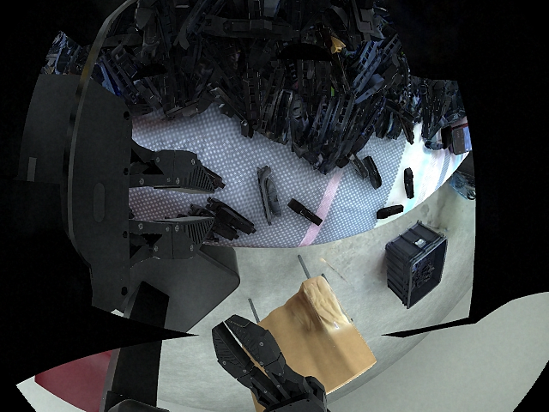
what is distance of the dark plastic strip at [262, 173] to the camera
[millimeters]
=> 253
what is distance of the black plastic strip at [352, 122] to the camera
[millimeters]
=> 235
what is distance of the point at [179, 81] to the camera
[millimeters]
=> 178
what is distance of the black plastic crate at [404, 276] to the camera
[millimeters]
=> 1362
